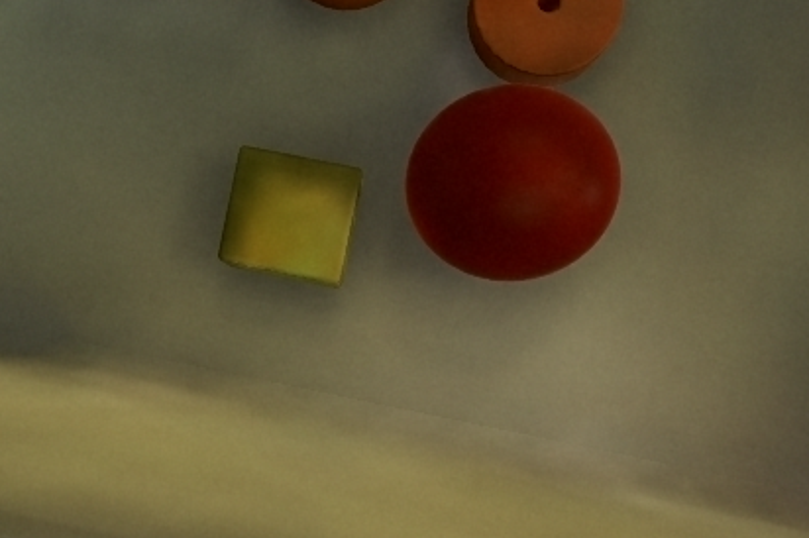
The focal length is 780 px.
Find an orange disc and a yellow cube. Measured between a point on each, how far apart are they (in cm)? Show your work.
Orange disc: pixel (570, 8), depth: about 18.7 cm
Yellow cube: pixel (317, 203), depth: about 18.4 cm
Difference across the image: about 7.7 cm
Depth difference = 18.7 - 18.4 = 0.3 cm
Straight-line distance = sqrt(difference across the image^2 + depth difference^2) = sqrt(7.7^2 + 0.3^2) = 7.7 cm
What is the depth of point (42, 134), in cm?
20.3
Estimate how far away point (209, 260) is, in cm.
20.2
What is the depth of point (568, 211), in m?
0.160
